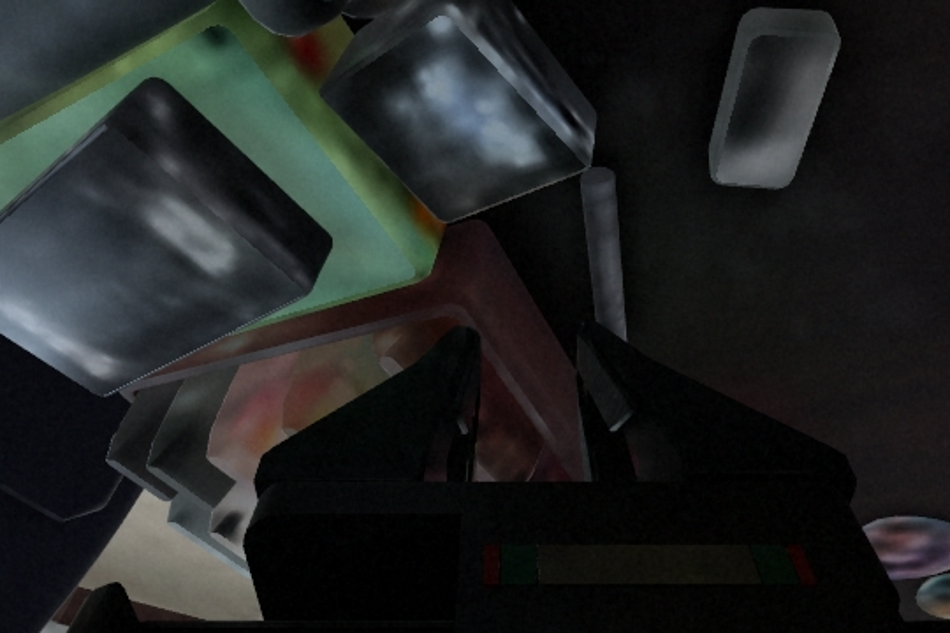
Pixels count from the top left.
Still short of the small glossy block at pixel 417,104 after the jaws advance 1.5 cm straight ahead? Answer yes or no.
yes
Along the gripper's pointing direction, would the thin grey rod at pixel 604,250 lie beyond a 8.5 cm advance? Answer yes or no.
no
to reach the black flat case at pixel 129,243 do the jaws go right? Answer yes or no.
no
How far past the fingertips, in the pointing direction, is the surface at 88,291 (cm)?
2.8 cm
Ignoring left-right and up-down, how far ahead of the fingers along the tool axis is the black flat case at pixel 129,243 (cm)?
2.0 cm
